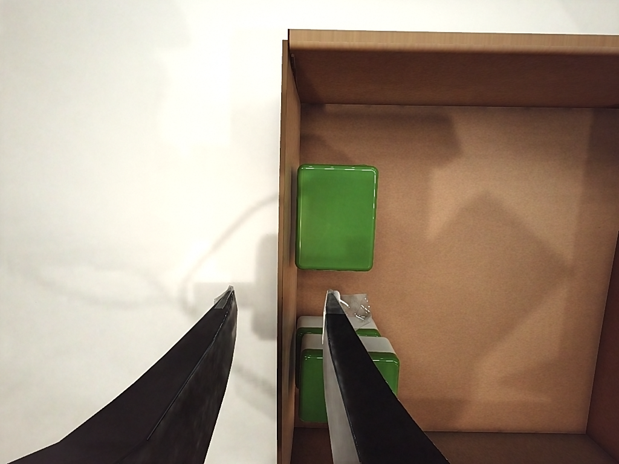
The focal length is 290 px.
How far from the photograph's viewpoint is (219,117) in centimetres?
16.0

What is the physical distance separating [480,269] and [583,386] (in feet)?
0.319

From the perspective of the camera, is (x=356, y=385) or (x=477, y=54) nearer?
(x=356, y=385)

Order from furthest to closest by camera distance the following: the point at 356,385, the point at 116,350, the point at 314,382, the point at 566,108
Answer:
the point at 116,350 → the point at 566,108 → the point at 314,382 → the point at 356,385

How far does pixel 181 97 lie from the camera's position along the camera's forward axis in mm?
159

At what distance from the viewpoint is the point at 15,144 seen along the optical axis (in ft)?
0.535

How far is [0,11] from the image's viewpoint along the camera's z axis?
0.155 metres

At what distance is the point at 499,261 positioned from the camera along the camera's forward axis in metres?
0.167

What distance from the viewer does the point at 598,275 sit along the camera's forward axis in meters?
0.167

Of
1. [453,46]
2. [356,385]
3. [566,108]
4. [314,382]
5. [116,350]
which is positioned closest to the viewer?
[356,385]

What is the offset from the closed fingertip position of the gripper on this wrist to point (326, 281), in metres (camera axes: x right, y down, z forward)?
(0.020, 0.001, 0.060)

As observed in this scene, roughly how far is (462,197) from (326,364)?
12.4 cm

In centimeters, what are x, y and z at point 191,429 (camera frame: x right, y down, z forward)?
(-2.9, 4.9, 7.4)

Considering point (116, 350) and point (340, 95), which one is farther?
point (116, 350)

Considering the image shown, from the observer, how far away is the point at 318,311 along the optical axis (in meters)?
0.171

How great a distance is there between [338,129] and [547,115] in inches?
4.36

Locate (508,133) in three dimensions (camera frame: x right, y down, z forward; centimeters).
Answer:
(10.7, -5.3, 15.8)

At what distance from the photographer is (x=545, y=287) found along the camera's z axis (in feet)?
0.552

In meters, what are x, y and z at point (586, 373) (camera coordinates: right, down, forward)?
(0.164, 0.084, 0.175)

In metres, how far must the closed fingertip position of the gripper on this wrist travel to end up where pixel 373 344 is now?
0.057

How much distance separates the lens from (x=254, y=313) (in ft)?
0.573

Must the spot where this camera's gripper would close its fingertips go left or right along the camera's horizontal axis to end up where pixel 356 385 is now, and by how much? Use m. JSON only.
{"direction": "right", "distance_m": 0.021}

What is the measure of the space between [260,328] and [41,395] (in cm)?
14.4

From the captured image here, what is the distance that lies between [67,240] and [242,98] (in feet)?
0.425

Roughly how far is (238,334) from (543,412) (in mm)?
190

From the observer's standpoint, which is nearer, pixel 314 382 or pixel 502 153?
pixel 314 382

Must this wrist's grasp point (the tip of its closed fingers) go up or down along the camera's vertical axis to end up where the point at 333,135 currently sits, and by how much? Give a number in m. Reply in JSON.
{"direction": "up", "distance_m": 0.080}
